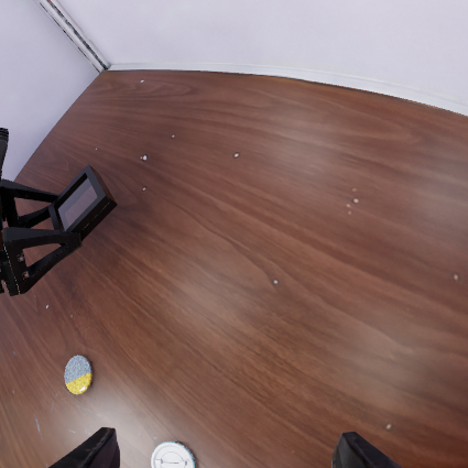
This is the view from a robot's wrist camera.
Prompt: Tell me whether the small black display box located at [85, 196] sits left of the fingers. True or false?
Response: True

Prompt: Is the round yellow-gray brooch located at [78, 374] sitting left or right of the fingertips?
Response: The round yellow-gray brooch located at [78, 374]? left.

Prompt: Does the TCP fall short of the small black display box located at [85, 196] after 0.1 meters along its heading? True or false?
Response: True

Prompt: how should the end effector move to reach the round brooch located at [164, 459], relative to itself
Response: Estimate: 0.05 meters to the left, 0.16 meters down and 0.11 meters forward.

Prompt: camera image wise should i go up or down to be aiming at the small black display box located at [85, 196]
Response: Camera frame says up.

Prompt: Which direction, left or right, aligns the end effector with pixel [302, 293]?
Response: Right, I think.

Prompt: Along the approach direction, how far must the gripper still advance to reach the round yellow-gray brooch located at [78, 374]?
Response: Around 0.19 meters to go.

